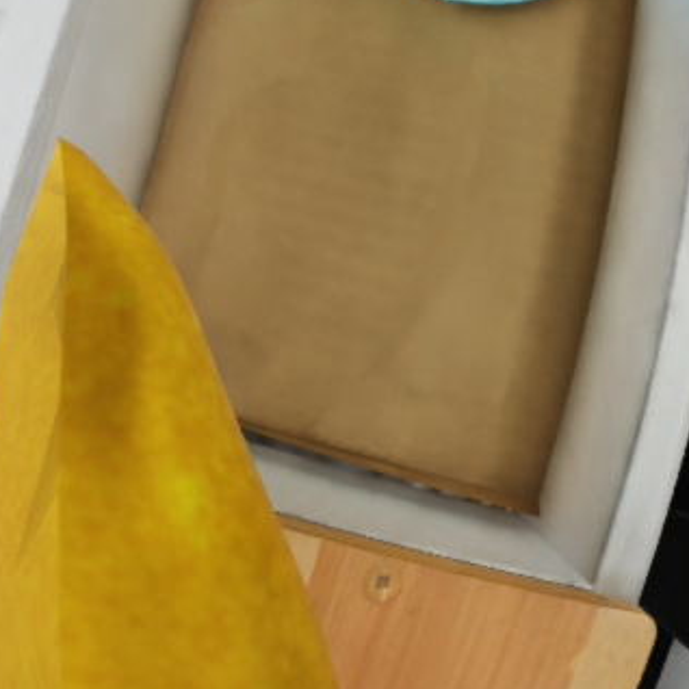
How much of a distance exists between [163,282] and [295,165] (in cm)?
19.2

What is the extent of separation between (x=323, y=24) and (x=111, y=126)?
3.19 inches

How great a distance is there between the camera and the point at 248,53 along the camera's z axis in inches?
10.47

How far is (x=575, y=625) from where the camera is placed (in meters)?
0.166

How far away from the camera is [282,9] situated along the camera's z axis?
0.263 m

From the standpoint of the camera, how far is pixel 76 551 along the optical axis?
0.060 metres

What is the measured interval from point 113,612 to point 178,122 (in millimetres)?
239

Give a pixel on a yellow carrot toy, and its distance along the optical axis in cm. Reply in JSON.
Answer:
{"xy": [159, 592], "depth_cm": 6.0}

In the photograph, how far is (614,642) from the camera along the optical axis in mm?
166

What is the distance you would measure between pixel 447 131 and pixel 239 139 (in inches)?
2.70

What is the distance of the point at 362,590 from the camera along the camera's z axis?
16.6cm

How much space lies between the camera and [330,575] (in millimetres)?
166

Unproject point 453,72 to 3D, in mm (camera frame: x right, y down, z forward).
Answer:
(37, -84, 252)

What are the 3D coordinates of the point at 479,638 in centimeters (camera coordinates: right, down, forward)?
(3.0, 6.1, 16.6)

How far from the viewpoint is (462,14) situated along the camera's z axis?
0.252m
